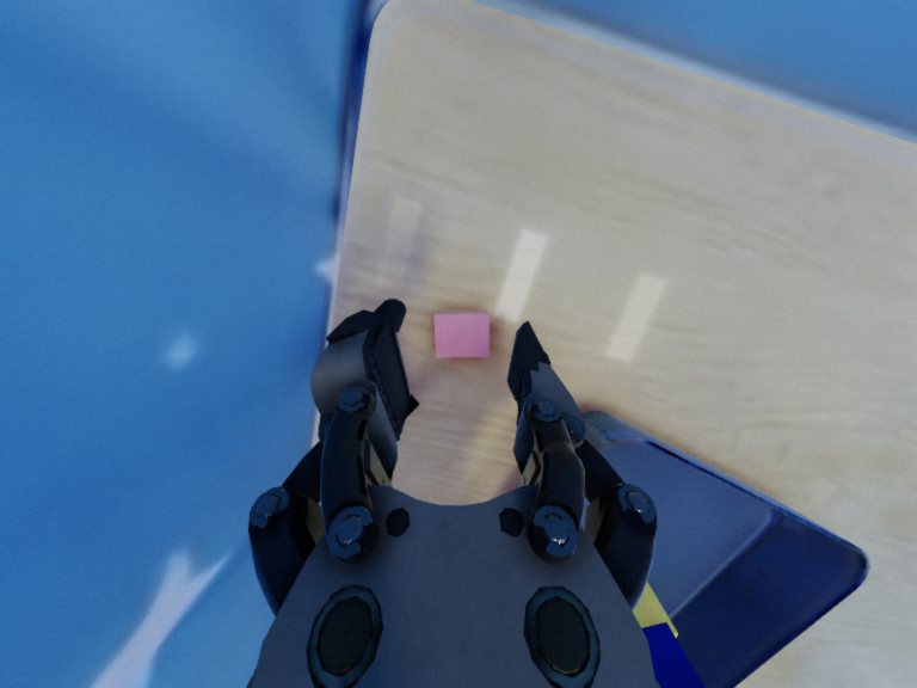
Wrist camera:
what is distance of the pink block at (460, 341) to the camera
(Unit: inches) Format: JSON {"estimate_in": 5.7}
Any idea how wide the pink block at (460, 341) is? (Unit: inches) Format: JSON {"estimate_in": 1.2}
